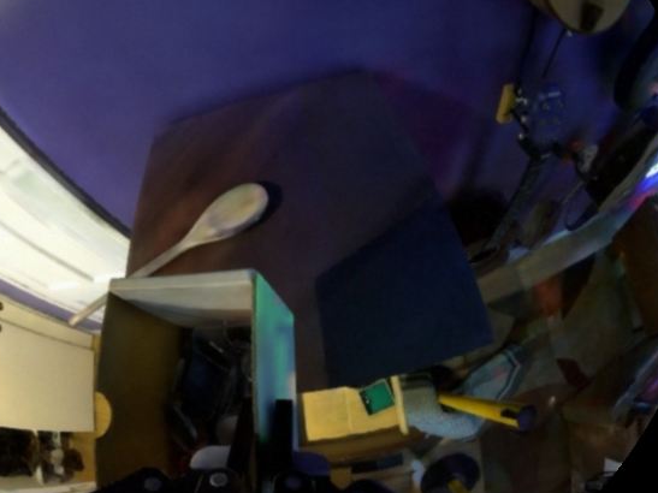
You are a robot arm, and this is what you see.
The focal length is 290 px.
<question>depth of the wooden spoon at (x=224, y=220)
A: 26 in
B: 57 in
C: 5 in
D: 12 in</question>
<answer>D</answer>
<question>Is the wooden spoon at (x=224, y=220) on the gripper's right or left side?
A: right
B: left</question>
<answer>B</answer>
